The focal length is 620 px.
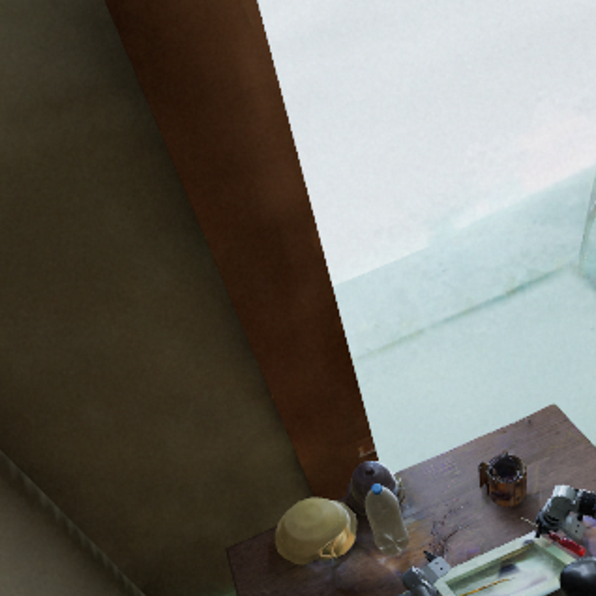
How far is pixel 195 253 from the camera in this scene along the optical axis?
1.73m

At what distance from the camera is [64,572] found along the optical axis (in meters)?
1.92

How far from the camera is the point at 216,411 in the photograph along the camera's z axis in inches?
81.62

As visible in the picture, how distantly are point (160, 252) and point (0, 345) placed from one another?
528mm

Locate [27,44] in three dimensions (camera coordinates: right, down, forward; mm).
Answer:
(-573, -507, 1353)

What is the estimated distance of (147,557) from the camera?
2.40 meters

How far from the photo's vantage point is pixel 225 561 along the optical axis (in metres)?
2.58

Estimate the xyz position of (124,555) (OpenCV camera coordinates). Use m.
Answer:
(-0.724, 1.077, 2.355)

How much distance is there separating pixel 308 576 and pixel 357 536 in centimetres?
21.1

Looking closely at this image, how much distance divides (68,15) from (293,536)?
1525mm

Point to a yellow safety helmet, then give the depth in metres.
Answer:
[306, 540], 1.877 metres

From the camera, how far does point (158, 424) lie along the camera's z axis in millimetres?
2025

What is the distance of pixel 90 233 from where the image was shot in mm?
1605

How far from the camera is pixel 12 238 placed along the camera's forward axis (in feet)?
5.08
